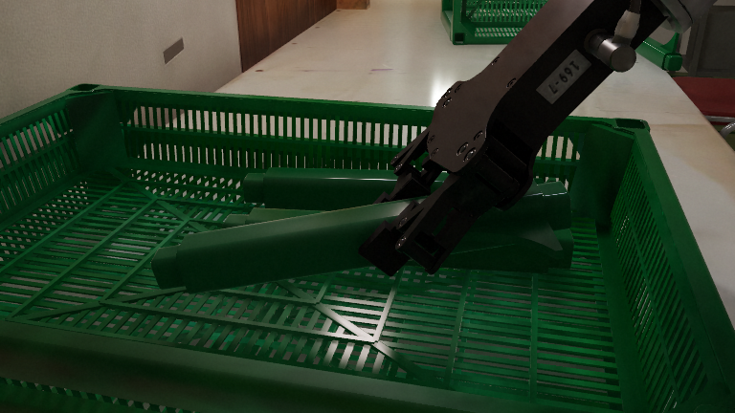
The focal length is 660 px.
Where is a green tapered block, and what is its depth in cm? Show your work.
Pixel: (253, 249)
Edge pixels: (288, 218), (297, 278)
Apparent size = sqrt((297 - 288)^2 + (278 - 218)^2) = 61 px
Real size: about 2.8 cm
Distance = focal length * real size / apparent size = 660 * 2.8 / 61 = 30.3 cm
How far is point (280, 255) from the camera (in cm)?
29.1
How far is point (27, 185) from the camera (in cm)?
43.4
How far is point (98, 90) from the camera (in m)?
0.481
